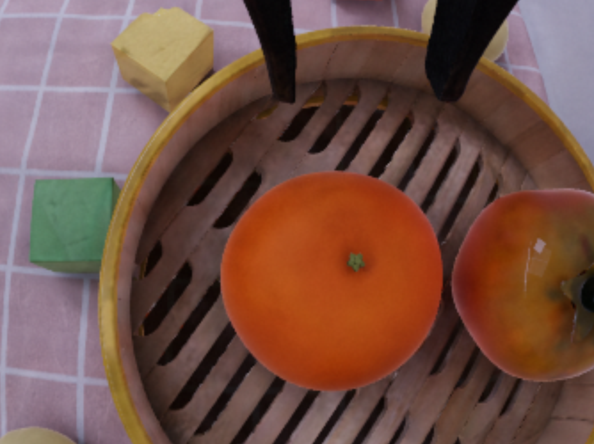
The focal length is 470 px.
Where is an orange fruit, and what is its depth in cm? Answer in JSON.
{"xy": [319, 272], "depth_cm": 13.1}
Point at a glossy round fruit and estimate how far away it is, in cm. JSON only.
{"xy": [537, 267], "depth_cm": 13.4}
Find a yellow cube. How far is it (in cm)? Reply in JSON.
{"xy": [164, 73], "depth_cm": 19.3}
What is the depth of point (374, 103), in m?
0.22
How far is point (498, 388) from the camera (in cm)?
19.1
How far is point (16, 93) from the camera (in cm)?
21.5
